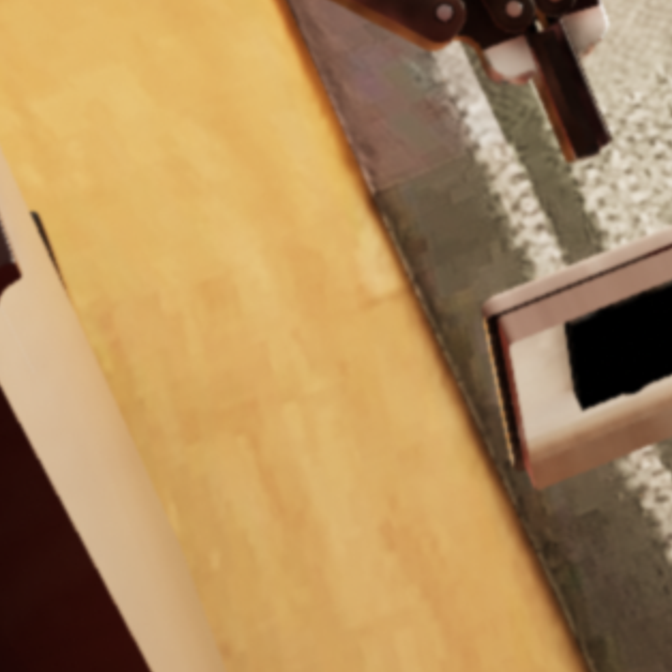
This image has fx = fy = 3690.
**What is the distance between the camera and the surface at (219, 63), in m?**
2.37 meters

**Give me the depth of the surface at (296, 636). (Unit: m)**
2.23 meters

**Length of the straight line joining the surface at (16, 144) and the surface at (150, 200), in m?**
0.10 meters

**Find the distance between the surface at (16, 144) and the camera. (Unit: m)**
2.37 meters

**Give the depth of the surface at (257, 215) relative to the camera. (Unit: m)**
2.33 meters

